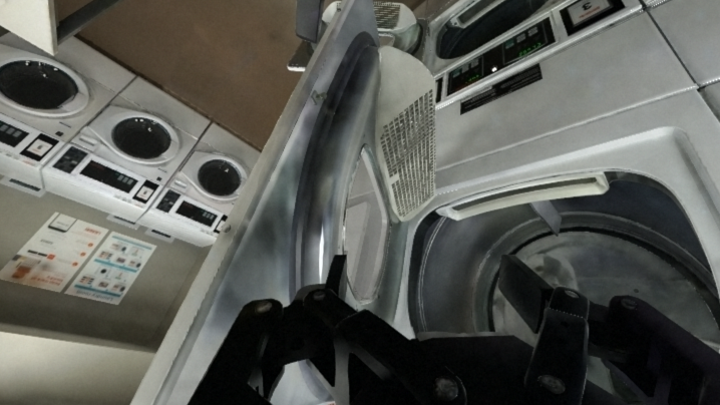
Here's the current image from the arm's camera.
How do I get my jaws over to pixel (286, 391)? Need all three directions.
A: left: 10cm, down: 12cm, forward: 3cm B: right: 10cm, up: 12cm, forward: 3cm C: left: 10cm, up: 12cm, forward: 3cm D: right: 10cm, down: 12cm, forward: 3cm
A

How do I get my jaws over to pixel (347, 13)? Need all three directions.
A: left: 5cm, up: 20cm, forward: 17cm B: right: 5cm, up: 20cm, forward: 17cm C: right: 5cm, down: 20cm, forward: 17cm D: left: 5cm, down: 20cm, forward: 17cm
A

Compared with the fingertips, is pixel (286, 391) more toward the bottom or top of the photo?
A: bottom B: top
A

